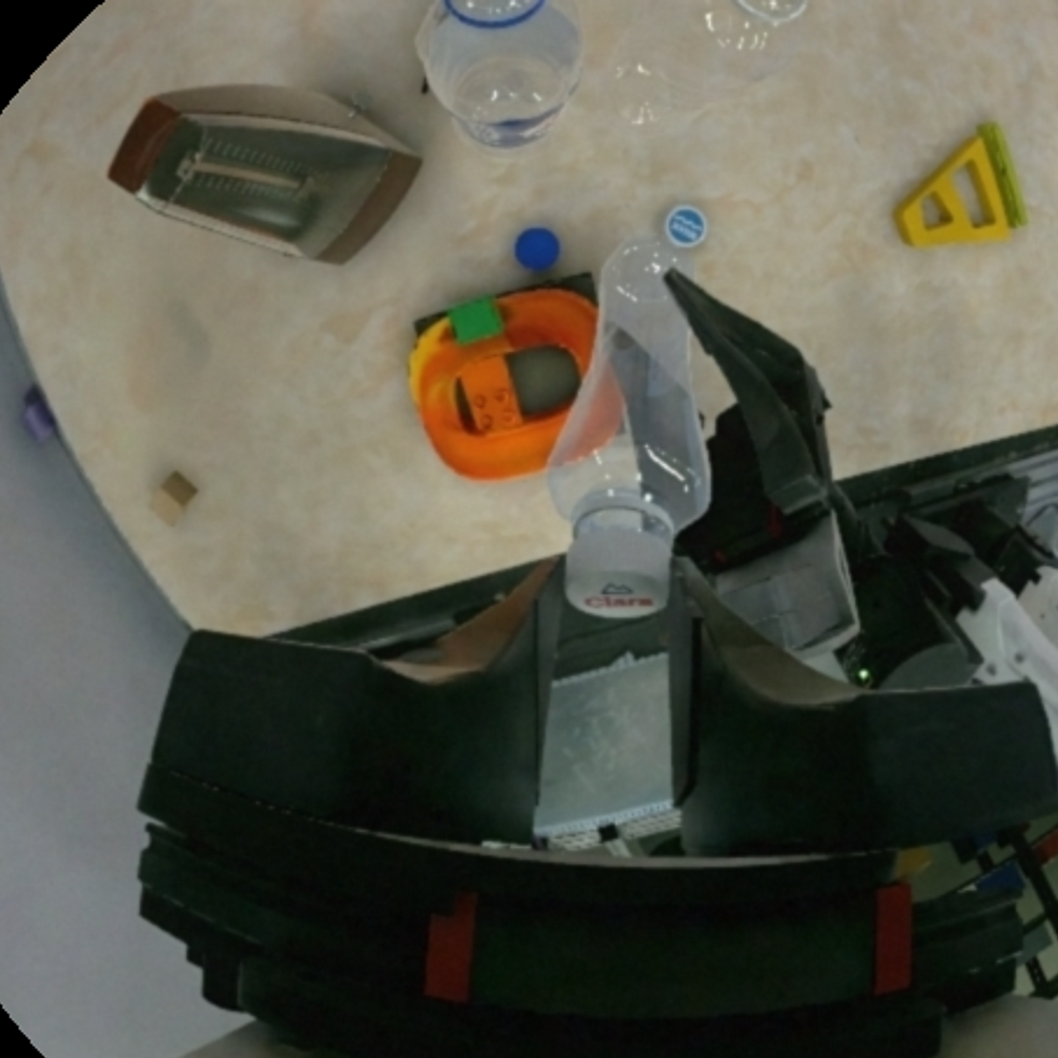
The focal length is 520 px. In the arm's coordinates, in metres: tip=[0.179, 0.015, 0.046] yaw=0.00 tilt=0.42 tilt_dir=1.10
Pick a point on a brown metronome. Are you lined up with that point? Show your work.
Brown metronome: pixel (378, 208)
Spot straight below the gripper: (589, 449)
Offset right in the image ≈ -0.111 m
Offset up in the image ≈ 0.110 m
Image right, in the arm's axes = (cos(yaw), sin(yaw)) = (cos(0.00), sin(0.00)) = (1.000, 0.000)
Image up, in the arm's axes = (-sin(yaw), cos(yaw)) = (0.000, 1.000)
Move = offset right × image right + offset up × image up = -0.111 × (1.000, 0.000) + 0.110 × (0.000, 1.000) = (-0.111, 0.110) m
New position = tip + move = (0.179, 0.015) + (-0.111, 0.110) = (0.068, 0.125) m
Distance to move = √((-0.111)² + 0.110²) = 0.156 m
Lined up (within 0.02 m)? 0.156 ≥ 0.02, so no
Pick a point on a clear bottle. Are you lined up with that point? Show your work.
Clear bottle: pixel (513, 73)
Spot straight below the gripper: (589, 449)
Offset right in the image ≈ -0.024 m
Offset up in the image ≈ 0.141 m
Image right, in the arm's axes = (cos(yaw), sin(yaw)) = (cos(0.00), sin(0.00)) = (1.000, 0.000)
Image up, in the arm's axes = (-sin(yaw), cos(yaw)) = (0.000, 1.000)
Move = offset right × image right + offset up × image up = -0.024 × (1.000, 0.000) + 0.141 × (0.000, 1.000) = (-0.024, 0.141) m
New position = tip + move = (0.179, 0.015) + (-0.024, 0.141) = (0.155, 0.156) m
Distance to move = √((-0.024)² + 0.141²) = 0.143 m
Lined up (within 0.02 m)? 0.143 ≥ 0.02, so no
